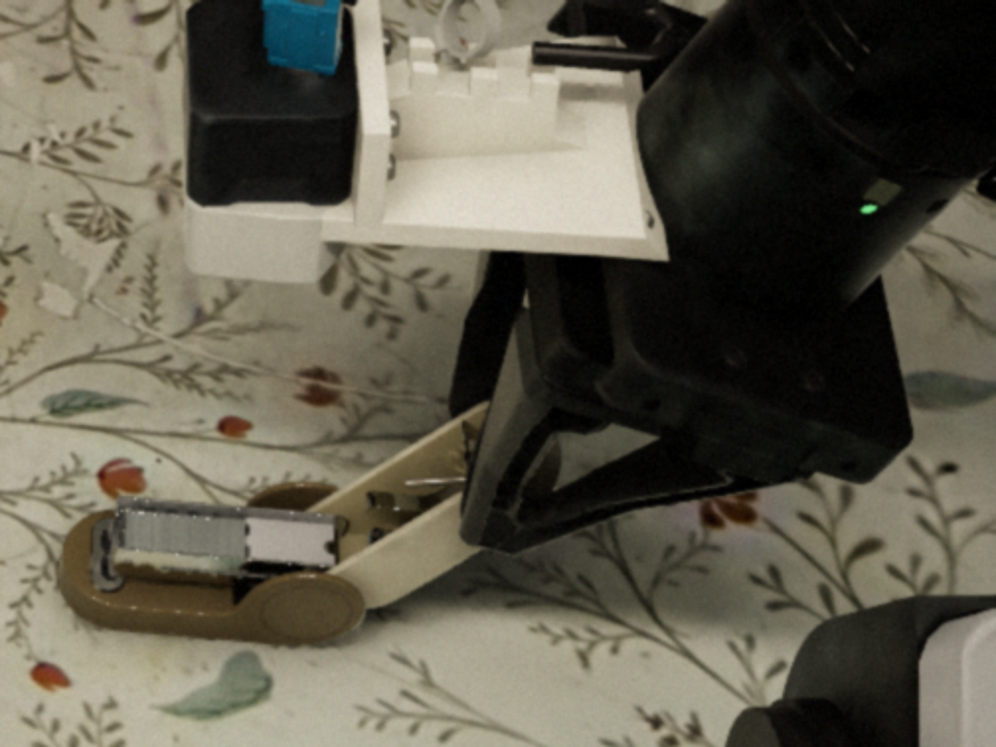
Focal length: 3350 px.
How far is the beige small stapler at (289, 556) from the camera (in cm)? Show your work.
Actual size ≈ 3.6 cm
Endpoints: (272, 486), (312, 643)
Size in the image = √((312 - 272)² + (643 - 486)²) = 162 px
Distance = focal length × actual size / size in the image = 3350 × 3.6 / 162 = 74.4 cm
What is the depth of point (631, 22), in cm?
67.1
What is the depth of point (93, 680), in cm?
72.9
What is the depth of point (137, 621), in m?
0.734
